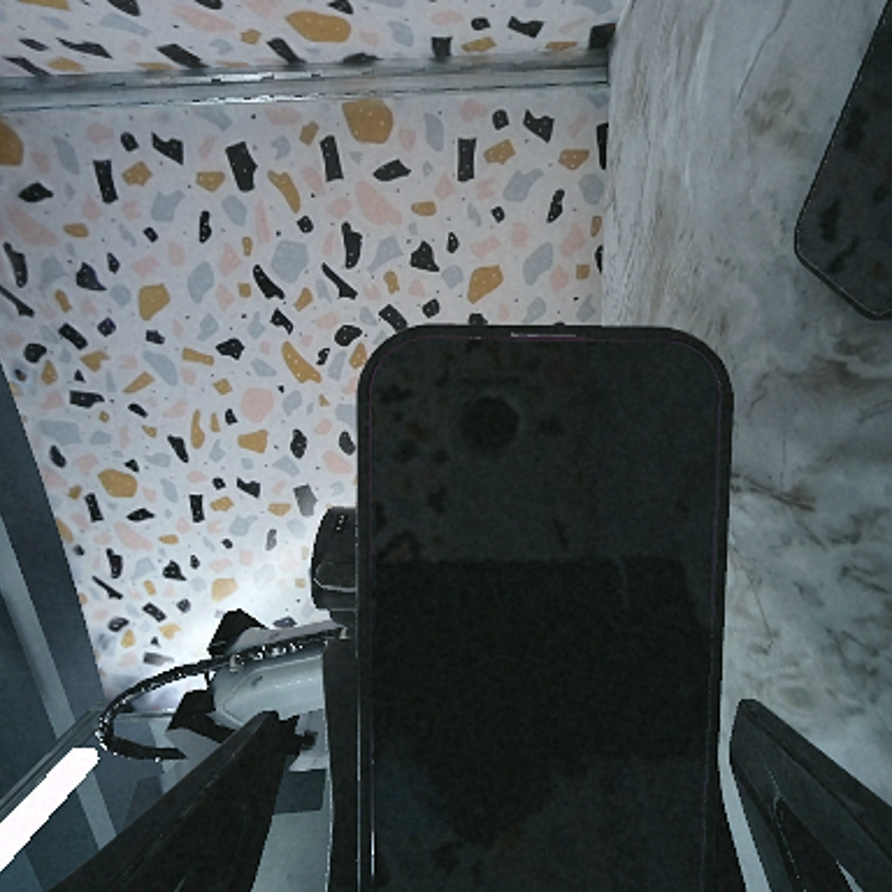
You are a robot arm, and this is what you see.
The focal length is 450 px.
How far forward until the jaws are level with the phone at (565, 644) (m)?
Approx. 0.007 m.

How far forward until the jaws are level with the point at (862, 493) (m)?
Approx. 0.097 m.

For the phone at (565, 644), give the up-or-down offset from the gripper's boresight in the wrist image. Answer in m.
0.016 m up.

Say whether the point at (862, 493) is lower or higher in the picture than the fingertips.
Higher.

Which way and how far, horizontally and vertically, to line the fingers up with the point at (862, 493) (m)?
0.145 m to the right; 0.004 m up.

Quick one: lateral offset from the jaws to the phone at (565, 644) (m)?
0.013 m to the right.

